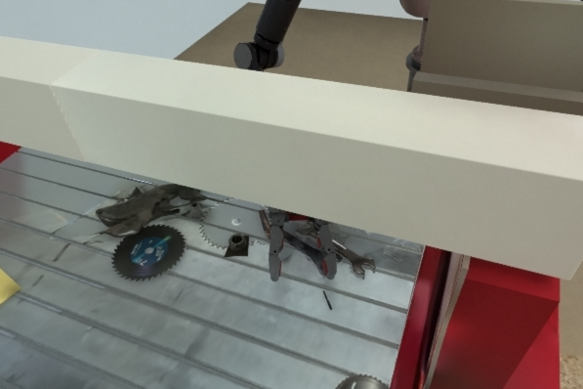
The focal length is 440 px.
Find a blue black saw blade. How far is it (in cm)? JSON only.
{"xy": [130, 266], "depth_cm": 111.1}
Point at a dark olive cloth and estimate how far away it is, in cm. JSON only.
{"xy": [129, 220], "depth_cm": 120.3}
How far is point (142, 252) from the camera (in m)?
1.14
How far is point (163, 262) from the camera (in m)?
1.11
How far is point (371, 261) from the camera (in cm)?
106.4
